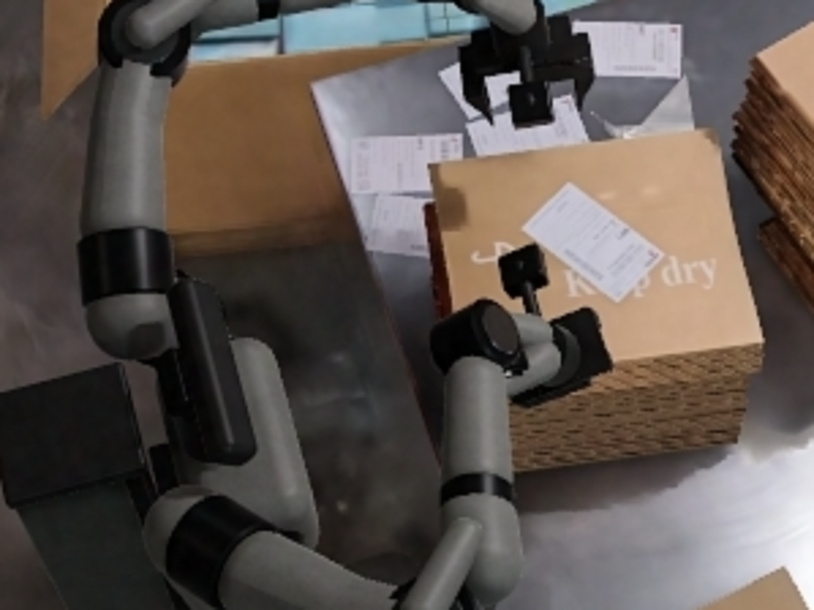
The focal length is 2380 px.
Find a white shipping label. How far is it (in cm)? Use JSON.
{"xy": [608, 257], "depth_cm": 243.6}
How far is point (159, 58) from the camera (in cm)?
220.8
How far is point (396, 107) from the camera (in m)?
2.817
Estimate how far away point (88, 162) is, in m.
2.198
